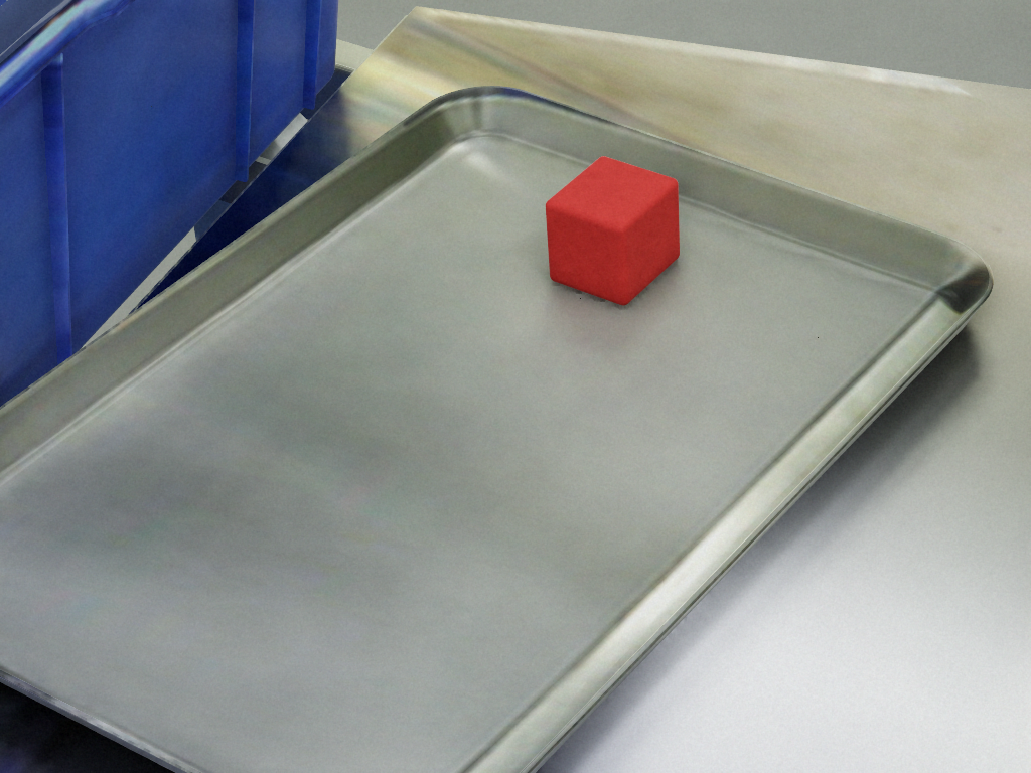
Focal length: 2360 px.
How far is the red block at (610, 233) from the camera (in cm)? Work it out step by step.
Physical span ≈ 5.2 cm
Opposite edges: (591, 293), (633, 165)
Span in the image = sqrt((633 - 591)^2 + (293 - 165)^2) = 135 px
Distance from the camera = focal length * physical span / span in the image = 2360 * 5.2 / 135 = 90.9 cm
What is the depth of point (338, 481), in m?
0.820
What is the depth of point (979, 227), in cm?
92.4
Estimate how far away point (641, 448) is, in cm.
82.4
